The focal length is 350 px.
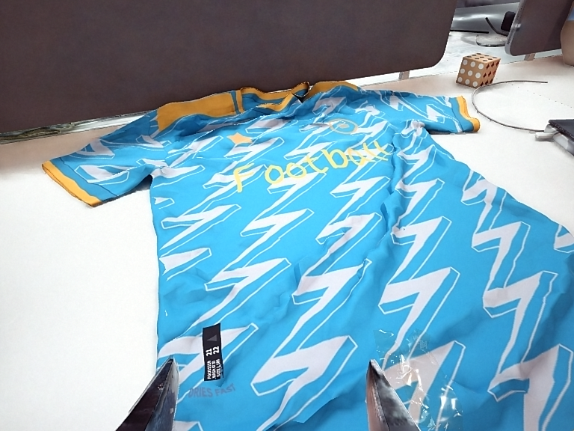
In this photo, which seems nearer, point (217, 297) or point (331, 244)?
point (217, 297)

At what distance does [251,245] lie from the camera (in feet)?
1.322

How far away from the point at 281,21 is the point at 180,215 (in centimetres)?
44.3

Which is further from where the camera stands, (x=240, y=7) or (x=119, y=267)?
(x=240, y=7)

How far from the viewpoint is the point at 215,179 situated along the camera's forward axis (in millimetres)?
506

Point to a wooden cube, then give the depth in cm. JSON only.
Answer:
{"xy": [481, 73], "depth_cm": 76.6}

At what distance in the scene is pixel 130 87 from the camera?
0.630m

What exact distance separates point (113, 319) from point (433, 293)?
31.1 cm

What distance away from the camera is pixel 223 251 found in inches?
15.60

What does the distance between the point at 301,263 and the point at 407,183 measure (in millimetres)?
224

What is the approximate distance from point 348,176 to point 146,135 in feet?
1.180

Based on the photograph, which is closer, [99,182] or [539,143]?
[99,182]

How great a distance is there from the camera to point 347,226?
1.379 feet

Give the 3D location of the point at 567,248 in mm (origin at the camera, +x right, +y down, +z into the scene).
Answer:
(307, 36, 382)

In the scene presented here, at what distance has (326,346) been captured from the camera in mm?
304

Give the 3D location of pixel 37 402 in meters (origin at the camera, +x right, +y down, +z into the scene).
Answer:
(-0.196, 0.146, 0.274)

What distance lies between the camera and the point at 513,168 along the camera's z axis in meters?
0.529

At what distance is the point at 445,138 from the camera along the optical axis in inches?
23.87
